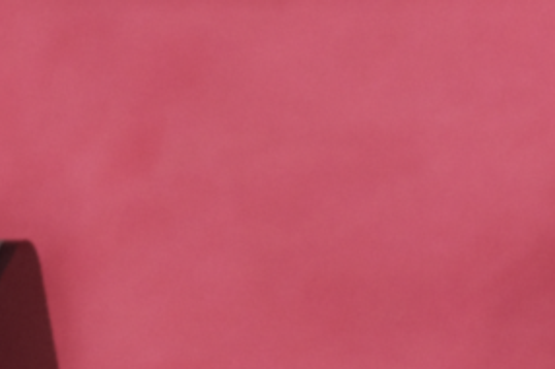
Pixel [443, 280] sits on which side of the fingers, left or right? right
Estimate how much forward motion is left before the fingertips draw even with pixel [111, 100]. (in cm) about 2.3 cm
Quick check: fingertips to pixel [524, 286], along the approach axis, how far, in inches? about 0.9 in
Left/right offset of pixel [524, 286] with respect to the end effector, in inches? 0.9 in to the right
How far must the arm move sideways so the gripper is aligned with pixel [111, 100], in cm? 2.2 cm to the left
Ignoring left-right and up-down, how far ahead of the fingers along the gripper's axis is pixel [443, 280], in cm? about 2.3 cm
